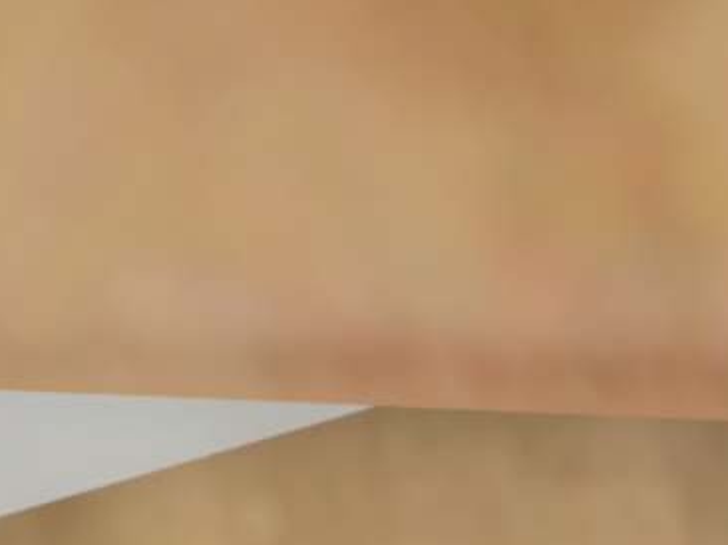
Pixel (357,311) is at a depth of 8.4cm.
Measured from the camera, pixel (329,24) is 8.5cm away.
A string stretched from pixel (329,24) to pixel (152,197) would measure 1.6cm.
